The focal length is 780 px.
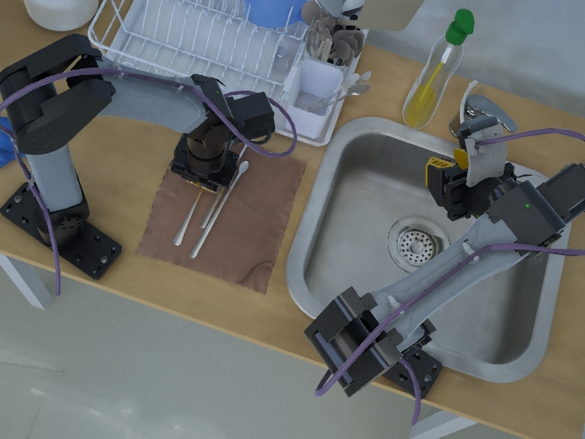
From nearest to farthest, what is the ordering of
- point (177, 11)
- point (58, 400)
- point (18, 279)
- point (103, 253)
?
point (103, 253)
point (177, 11)
point (18, 279)
point (58, 400)

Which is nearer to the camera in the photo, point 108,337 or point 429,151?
point 429,151

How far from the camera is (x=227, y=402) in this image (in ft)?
6.794

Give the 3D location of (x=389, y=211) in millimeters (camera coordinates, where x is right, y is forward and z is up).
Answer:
(188, 1507, 15)

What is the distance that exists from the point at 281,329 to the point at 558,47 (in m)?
0.713

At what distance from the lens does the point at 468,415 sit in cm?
122.3

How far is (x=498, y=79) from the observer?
153.4 centimetres

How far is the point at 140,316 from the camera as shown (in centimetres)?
213.1

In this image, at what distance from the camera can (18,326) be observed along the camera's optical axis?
6.847 ft

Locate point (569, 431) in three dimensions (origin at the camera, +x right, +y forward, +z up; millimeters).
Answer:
(436, 1227, -333)

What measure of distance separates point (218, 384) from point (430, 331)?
110.5 centimetres

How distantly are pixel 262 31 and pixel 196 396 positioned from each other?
1051 mm

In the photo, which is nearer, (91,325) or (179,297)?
(179,297)

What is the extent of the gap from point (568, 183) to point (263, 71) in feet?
2.171

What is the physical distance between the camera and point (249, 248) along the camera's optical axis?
1.282m

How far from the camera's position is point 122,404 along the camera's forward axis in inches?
80.35

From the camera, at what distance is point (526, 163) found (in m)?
1.398
